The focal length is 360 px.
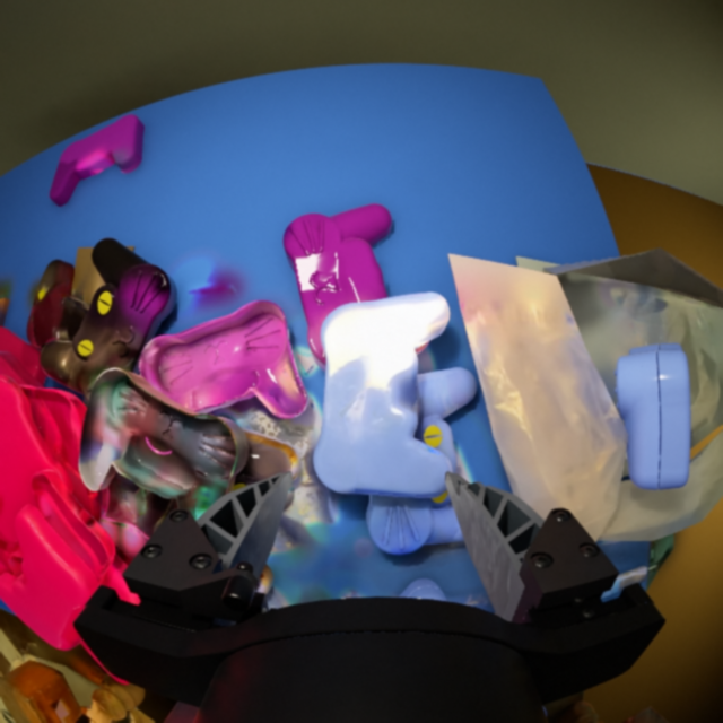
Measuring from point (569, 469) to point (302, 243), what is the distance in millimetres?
222

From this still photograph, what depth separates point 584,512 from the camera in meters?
0.172

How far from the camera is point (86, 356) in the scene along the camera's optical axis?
21.3 cm

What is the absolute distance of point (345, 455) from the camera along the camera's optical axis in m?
0.198

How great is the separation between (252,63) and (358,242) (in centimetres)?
65.4

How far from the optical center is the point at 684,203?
2.785 ft

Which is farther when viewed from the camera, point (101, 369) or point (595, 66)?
point (595, 66)

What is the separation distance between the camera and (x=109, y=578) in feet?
0.604

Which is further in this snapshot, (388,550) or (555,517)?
(388,550)

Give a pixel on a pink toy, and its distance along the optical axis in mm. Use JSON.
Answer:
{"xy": [51, 599], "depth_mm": 149}

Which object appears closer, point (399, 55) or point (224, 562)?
point (224, 562)

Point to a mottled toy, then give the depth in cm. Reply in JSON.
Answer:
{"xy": [196, 473], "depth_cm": 20.6}

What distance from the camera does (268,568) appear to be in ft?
0.745

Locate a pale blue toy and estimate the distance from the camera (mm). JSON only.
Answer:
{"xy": [358, 444], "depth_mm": 199}

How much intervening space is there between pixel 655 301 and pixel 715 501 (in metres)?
0.198

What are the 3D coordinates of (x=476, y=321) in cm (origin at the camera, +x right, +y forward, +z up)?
(6.2, 18.7, 2.2)

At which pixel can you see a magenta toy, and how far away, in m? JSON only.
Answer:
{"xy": [258, 336], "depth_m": 0.254}

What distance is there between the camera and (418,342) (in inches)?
8.41

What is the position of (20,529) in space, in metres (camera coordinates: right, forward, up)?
(-0.236, 0.149, -0.116)

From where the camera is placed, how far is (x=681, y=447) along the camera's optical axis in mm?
146

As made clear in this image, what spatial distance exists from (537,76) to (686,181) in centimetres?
81.4
